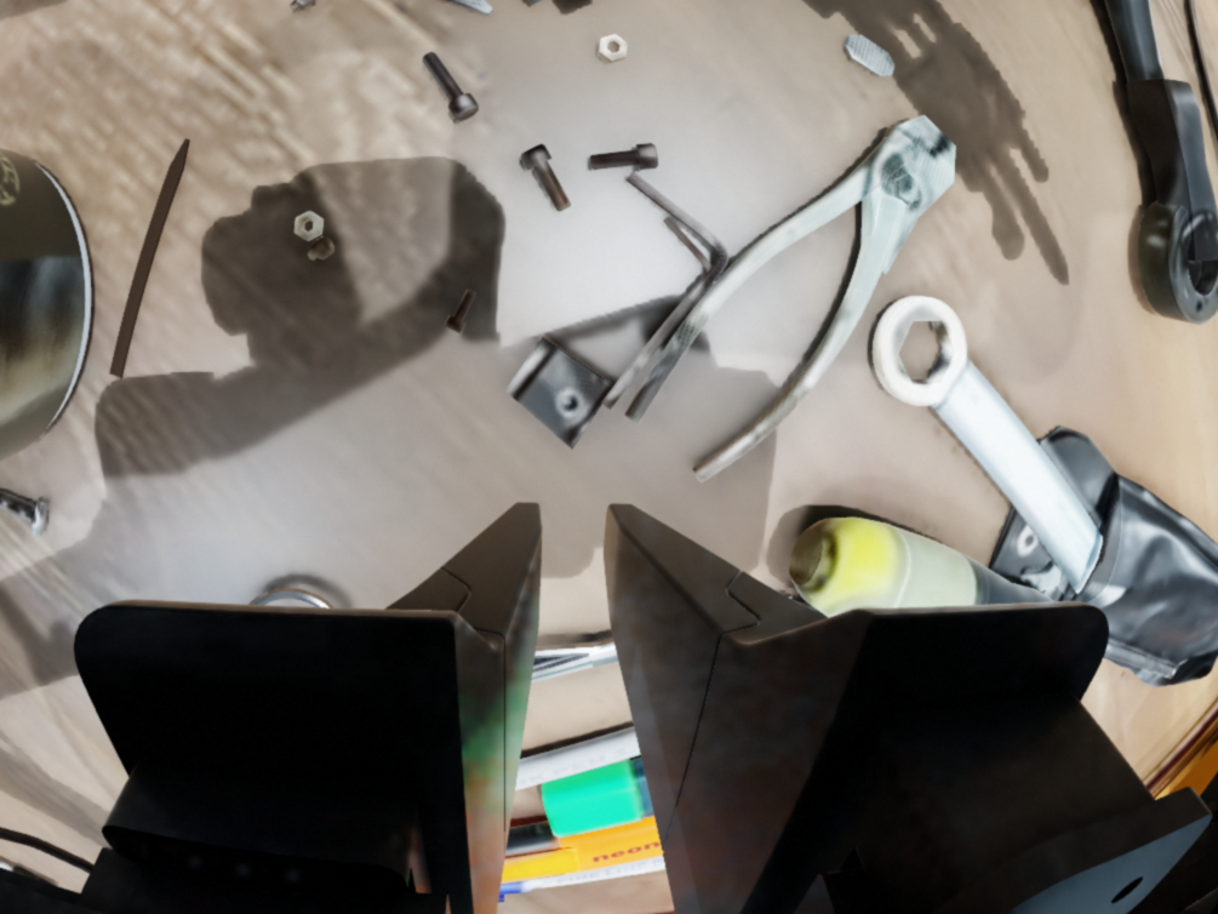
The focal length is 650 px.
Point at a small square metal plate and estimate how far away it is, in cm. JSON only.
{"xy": [555, 378], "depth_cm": 16.2}
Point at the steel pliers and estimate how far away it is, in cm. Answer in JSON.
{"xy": [888, 199], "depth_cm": 13.5}
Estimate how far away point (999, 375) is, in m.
0.16
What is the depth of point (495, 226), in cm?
14.9
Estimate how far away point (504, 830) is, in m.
0.08
